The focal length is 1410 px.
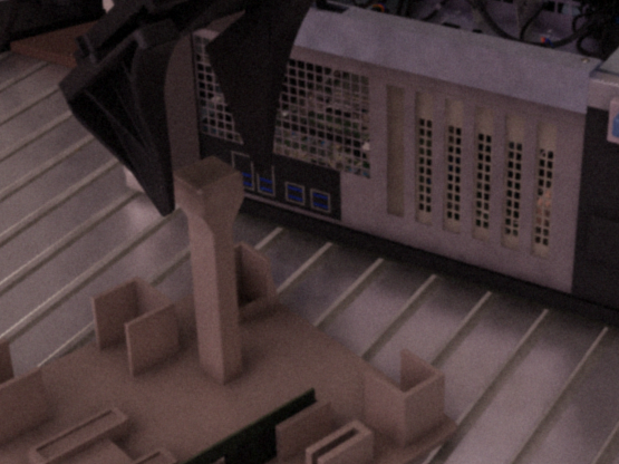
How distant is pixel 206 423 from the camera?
80.2 cm

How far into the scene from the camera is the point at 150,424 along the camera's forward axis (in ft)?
2.635

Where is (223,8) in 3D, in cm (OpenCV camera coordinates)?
(-4.3, -11.3, 70.6)

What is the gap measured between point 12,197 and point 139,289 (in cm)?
21.0

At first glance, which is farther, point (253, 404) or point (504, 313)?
point (504, 313)

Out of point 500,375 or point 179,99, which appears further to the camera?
point 179,99

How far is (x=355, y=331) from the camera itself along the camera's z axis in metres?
0.878

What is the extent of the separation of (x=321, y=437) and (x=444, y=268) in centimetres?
17.1

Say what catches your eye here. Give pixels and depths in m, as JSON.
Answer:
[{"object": "parts holder tray", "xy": [355, 442], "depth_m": 0.750}, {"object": "green memory module", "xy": [219, 456], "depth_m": 0.745}]

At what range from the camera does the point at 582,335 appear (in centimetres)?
86.8

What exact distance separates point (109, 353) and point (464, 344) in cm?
21.5

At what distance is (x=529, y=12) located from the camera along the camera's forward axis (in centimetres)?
119.8

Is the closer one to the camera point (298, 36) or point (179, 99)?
point (298, 36)

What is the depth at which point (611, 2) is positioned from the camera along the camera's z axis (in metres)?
1.138

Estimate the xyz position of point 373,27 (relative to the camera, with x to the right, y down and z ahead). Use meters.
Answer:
(0.038, -0.124, 0.846)

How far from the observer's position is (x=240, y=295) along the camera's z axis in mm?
904

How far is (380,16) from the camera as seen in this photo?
0.854 metres

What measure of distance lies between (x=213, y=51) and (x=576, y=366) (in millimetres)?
287
